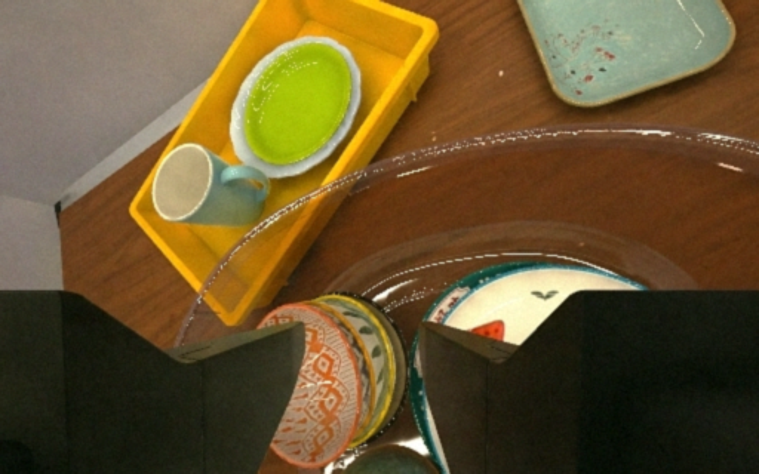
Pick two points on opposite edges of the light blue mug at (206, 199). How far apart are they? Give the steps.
Real size: about 7.5 cm
Opposite edges: (198, 225), (220, 158)
Size in pixels = sqrt((220 - 198)^2 + (225 - 158)^2) = 71 px
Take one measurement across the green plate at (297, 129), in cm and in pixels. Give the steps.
Real size: about 15.4 cm
Opposite edges: (252, 149), (343, 57)
Size in pixels = sqrt((343 - 252)^2 + (149 - 57)^2) = 129 px
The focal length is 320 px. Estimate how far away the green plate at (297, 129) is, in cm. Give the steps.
Distance from the camera = focal length * real size / size in pixels = 320 * 15.4 / 129 = 38.2 cm
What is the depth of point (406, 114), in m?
0.376
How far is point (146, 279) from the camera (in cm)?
48.3
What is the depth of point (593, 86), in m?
0.302
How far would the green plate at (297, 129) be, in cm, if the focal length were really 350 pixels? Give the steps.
Distance from the camera = focal length * real size / size in pixels = 350 * 15.4 / 129 = 41.8 cm
